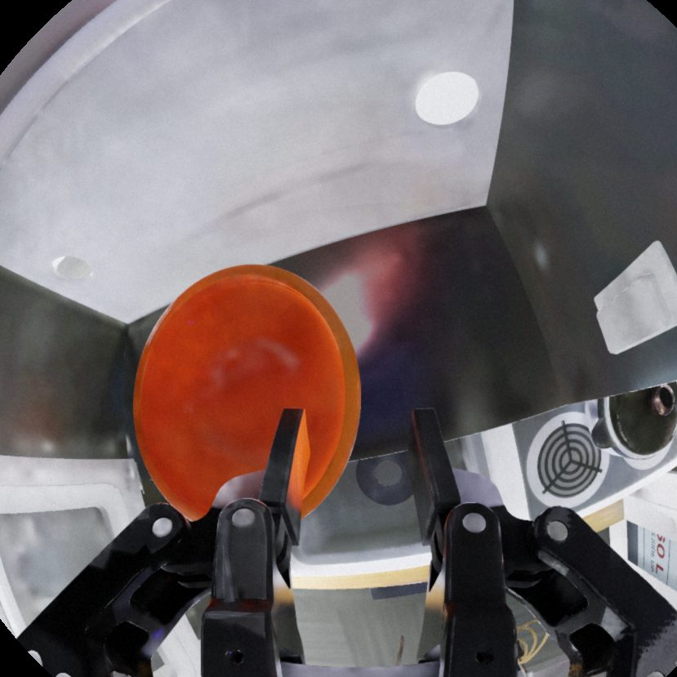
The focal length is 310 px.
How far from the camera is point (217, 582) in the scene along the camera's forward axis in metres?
0.041

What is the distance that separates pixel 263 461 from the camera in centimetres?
14.3

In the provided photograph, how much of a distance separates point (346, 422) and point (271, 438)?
0.231 ft

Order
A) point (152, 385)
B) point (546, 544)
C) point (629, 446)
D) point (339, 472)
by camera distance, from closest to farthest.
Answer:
point (546, 544)
point (339, 472)
point (152, 385)
point (629, 446)

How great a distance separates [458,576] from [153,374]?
0.482ft

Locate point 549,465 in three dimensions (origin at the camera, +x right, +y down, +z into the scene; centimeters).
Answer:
(23.8, 14.4, 27.5)

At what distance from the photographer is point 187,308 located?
13.5 cm

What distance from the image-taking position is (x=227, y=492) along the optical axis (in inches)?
2.70

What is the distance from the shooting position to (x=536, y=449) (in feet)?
0.936

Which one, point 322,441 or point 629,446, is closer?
point 322,441

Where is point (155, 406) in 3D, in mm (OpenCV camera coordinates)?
(-90, 32, 132)

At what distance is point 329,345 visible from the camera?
0.434 ft

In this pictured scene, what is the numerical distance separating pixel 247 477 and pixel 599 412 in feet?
1.111

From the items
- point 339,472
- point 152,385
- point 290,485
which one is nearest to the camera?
point 290,485

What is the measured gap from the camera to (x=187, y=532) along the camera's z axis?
5.1 cm

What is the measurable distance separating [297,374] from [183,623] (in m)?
0.200

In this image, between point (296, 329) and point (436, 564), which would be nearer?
point (436, 564)

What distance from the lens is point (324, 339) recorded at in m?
0.134

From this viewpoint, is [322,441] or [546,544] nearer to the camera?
[546,544]

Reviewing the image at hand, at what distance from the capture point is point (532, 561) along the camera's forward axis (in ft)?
0.144

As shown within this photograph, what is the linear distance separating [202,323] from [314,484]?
0.307 ft

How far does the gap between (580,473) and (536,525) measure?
1.120ft

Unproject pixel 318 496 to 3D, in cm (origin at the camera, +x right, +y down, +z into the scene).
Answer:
(-0.7, 5.1, 9.1)
